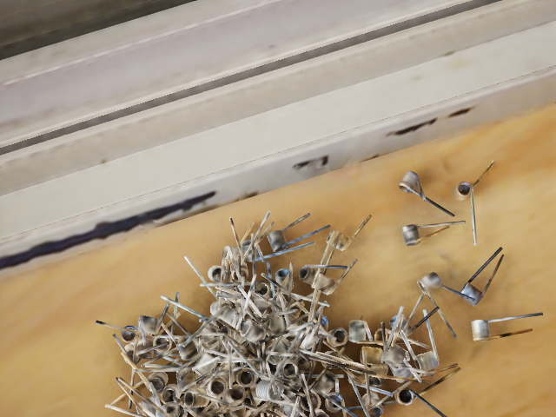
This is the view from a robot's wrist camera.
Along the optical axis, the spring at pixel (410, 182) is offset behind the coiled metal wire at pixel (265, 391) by 1.1 inches.
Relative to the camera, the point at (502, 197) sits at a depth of 6.8 inches.
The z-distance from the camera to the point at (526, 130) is 7.0 inches.
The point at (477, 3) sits 6.5 inches from the camera.
